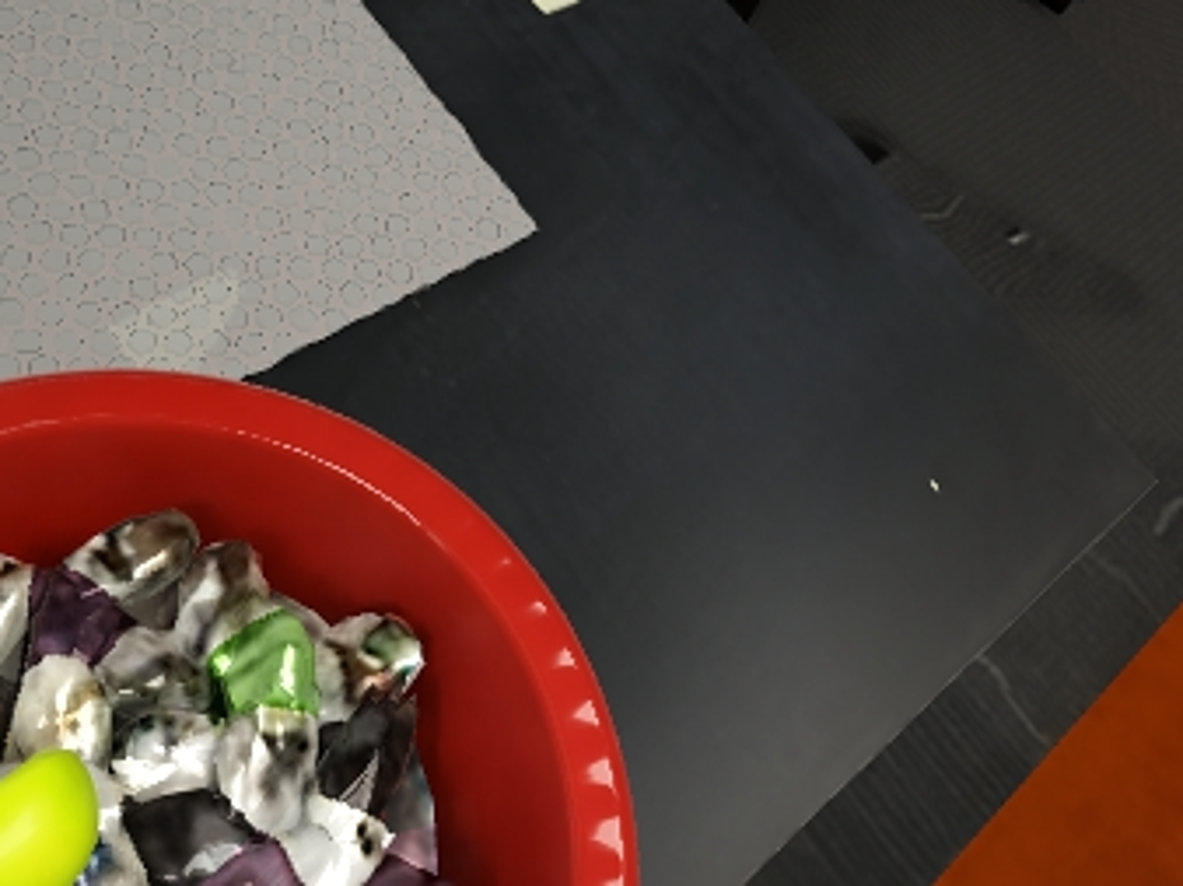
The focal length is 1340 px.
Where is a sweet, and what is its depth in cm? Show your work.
Pixel: (166, 674)
Endpoints: (95, 676), (195, 666)
Span in the image = √((195 − 95)² + (676 − 666)²) = 100 px
Physical span ≈ 1.7 cm
Depth = focal length × physical span ÷ span in the image = 1340 × 1.7 ÷ 100 = 22.8 cm
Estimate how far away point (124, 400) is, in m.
0.25
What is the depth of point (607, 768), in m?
0.25
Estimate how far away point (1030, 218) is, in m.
1.69
